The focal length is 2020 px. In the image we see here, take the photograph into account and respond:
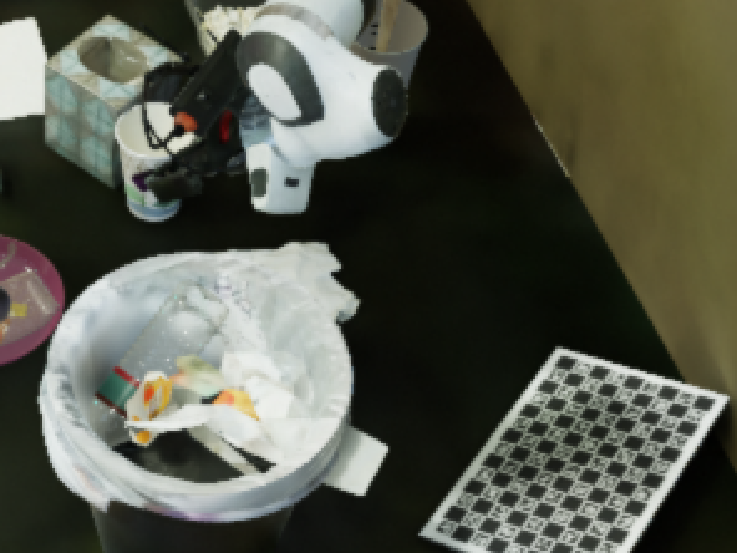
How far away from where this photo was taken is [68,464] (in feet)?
5.787

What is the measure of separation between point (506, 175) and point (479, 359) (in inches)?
11.26

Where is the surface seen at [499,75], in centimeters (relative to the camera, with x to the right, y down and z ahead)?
(16.2, -24.8, 250.6)

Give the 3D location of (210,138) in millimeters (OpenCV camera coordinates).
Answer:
(-168, -147, 2136)

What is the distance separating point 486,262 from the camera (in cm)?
229.9

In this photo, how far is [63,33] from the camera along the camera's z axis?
2.472m

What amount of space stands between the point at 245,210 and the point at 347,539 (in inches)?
17.94

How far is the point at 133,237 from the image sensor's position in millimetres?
2265

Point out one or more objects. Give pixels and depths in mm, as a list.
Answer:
- lined bin (73, 379): 1805 mm
- crumpled wrapper (158, 389): 1815 mm

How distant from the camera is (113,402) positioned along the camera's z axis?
1850 mm

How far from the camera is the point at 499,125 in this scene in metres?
2.448

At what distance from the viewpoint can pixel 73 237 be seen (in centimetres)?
225.5

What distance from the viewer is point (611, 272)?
2.310m
